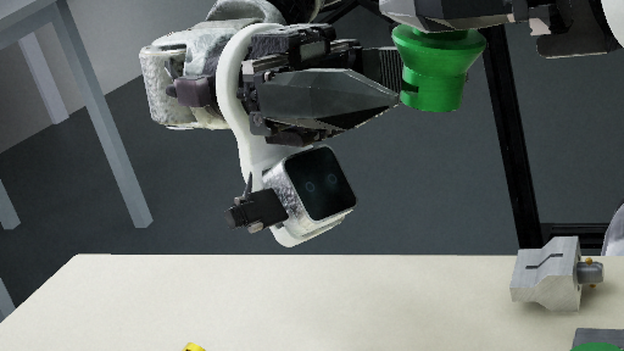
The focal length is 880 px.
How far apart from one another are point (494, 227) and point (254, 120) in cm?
173.1

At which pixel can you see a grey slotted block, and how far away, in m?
(551,282), 0.575 m

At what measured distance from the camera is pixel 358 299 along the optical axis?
662 mm

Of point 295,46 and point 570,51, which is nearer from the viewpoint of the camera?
point 570,51

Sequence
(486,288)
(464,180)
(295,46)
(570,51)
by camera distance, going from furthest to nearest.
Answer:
(464,180) → (486,288) → (295,46) → (570,51)

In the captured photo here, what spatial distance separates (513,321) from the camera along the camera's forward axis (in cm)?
59.0

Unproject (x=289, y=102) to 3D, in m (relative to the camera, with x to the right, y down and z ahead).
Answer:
(-0.011, -0.035, 0.432)

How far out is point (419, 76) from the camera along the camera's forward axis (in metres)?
0.41

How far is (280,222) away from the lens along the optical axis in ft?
1.59

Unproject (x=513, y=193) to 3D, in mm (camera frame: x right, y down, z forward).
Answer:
(395, 35, 1731)

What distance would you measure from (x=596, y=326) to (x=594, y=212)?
1.57 meters

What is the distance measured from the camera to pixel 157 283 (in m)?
0.77

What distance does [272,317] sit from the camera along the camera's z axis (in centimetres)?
67.1

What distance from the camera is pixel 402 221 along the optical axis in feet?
7.42

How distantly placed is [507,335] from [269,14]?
263 mm

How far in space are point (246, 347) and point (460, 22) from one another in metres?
0.35

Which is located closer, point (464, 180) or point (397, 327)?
point (397, 327)

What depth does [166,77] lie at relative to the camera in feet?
1.71
